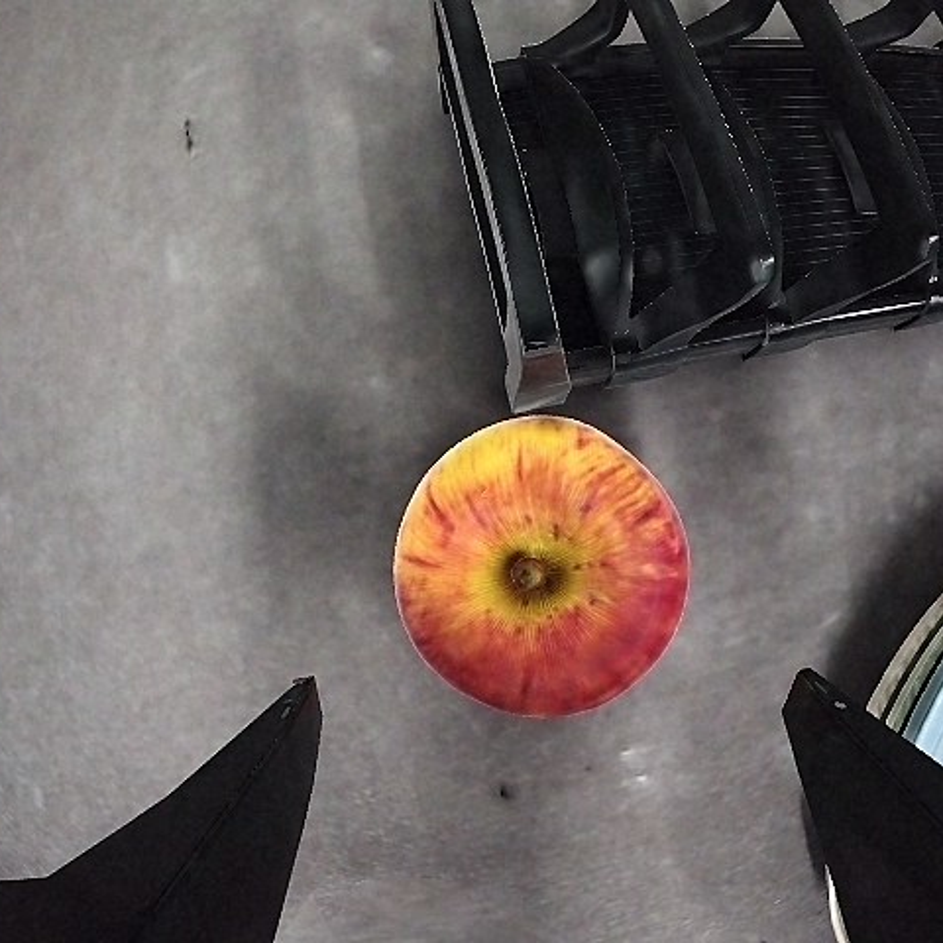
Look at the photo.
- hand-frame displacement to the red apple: left by 0.7 centimeters, up by 1.2 centimeters and forward by 2.6 centimeters
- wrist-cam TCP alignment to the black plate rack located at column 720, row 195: right by 3.7 centimeters and up by 8.6 centimeters
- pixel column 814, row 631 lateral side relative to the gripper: right
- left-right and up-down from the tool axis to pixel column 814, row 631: right by 9.1 centimeters and down by 4.3 centimeters
